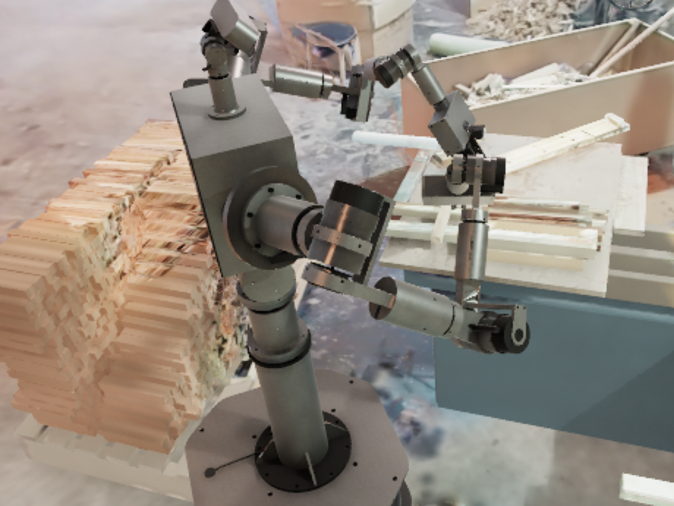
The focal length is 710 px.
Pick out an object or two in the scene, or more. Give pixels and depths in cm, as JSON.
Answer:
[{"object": "wooden pallet", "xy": [85, 451], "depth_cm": 216.3}]

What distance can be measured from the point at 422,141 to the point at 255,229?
2.919ft

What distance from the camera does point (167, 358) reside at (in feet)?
6.905

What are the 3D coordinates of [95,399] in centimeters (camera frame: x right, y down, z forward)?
(-71.4, 43.5, 216.0)

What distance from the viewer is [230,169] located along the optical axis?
1170 millimetres

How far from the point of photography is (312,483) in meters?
1.742

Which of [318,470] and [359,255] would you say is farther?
[318,470]

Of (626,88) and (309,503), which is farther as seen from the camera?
(626,88)

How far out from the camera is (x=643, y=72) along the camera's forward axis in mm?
2913

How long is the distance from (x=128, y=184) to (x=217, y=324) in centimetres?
51.5

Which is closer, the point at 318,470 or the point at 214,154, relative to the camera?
the point at 214,154

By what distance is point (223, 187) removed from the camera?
118.4 cm

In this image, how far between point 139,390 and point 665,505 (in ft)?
4.666

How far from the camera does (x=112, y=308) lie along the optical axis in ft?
7.106

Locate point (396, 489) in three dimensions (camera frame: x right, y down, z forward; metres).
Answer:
(0.144, 0.569, 1.710)

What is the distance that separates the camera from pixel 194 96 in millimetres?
1336

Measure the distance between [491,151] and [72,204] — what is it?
1.242 metres

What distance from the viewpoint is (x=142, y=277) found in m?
2.185
